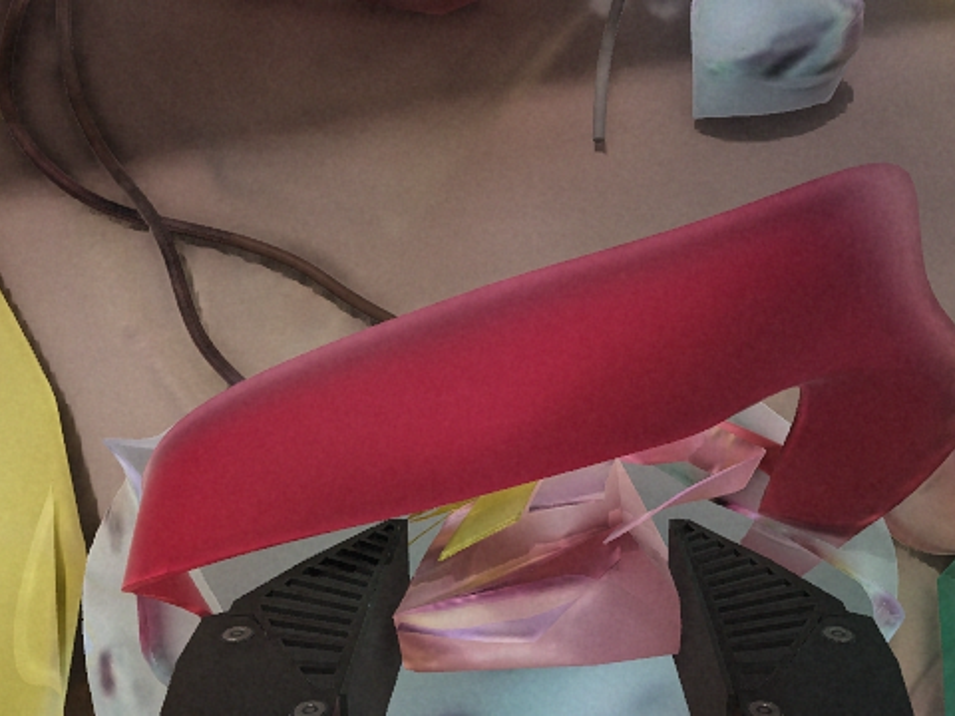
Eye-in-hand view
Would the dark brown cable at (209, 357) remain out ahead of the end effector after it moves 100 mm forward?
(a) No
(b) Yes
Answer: (b) Yes
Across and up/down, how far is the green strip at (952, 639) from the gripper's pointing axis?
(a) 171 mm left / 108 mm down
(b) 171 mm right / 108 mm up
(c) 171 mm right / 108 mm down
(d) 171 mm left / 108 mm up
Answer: (c) 171 mm right / 108 mm down
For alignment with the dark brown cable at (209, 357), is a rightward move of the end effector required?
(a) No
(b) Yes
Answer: (a) No
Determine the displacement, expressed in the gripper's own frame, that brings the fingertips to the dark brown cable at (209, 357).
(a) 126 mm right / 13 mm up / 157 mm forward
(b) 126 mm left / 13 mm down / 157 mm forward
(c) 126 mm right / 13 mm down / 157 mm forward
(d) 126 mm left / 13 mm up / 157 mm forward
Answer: (d) 126 mm left / 13 mm up / 157 mm forward
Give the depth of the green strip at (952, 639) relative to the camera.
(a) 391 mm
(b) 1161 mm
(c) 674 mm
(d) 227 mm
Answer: (a) 391 mm
